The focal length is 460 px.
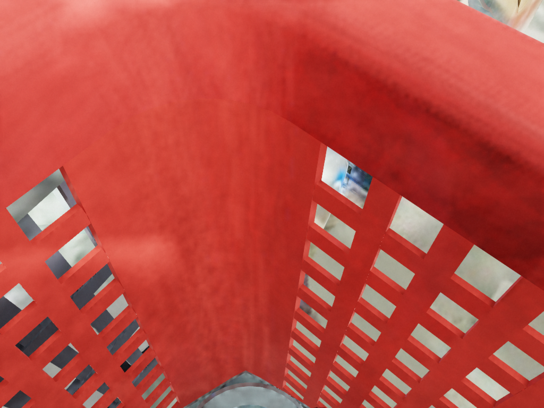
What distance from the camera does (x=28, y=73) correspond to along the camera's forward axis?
3.9cm

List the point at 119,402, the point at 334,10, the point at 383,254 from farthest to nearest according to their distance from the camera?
the point at 383,254 > the point at 119,402 > the point at 334,10

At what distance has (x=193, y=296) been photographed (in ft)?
0.281

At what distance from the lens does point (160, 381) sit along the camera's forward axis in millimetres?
739

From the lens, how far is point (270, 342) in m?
0.101

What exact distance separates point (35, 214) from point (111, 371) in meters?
0.104

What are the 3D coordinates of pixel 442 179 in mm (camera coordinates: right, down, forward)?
(16, -2, 42)

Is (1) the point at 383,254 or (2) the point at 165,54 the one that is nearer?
(2) the point at 165,54

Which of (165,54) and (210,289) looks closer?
(165,54)

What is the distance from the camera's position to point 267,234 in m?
0.071

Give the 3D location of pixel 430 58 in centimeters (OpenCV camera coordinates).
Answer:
(1.3, -1.2, 3.8)

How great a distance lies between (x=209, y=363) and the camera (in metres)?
0.112

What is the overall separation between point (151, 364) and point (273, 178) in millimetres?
202

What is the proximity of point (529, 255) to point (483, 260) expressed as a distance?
0.900 m

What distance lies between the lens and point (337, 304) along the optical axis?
70 mm

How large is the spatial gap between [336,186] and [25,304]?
0.597m

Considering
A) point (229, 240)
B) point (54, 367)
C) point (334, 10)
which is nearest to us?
point (334, 10)

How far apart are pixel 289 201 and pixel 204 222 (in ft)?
0.053

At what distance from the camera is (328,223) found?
2.942 ft

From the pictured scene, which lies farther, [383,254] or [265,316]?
[383,254]

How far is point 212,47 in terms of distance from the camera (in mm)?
47

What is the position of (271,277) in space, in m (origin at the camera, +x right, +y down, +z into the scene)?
(0.000, 0.013, 0.080)

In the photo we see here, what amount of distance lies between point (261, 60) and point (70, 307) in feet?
0.132
